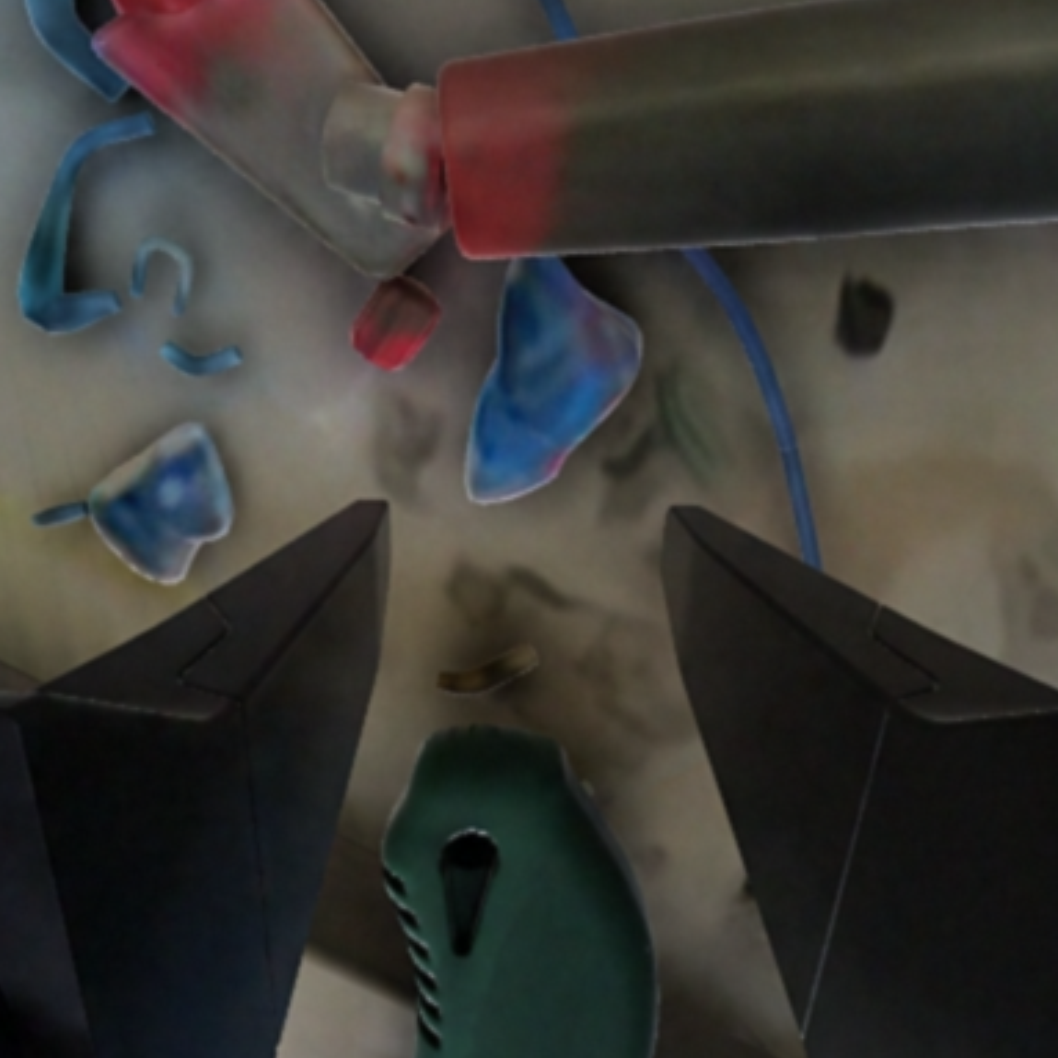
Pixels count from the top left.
Q: What is the length of the blue scrap at <523, 443> at its widest or tallest, whichever is longer in metres?
A: The physical length of the blue scrap at <523, 443> comes to roughly 0.033 metres.
Q: Distance of the blue scrap at <523, 443> relative to the green utility knife at <531, 1056> in metres?
A: Measured point to point, the green utility knife at <531, 1056> and the blue scrap at <523, 443> are 0.091 metres apart.
Q: I'm curious how wide the blue scrap at <523, 443> is. Use metres.
A: The width of the blue scrap at <523, 443> is 0.021 metres.
Q: Camera-to-bent teal-blue strip at <37, 274> range in metres?
A: Along the camera's viewing axis, the bent teal-blue strip at <37, 274> is 0.125 metres out.
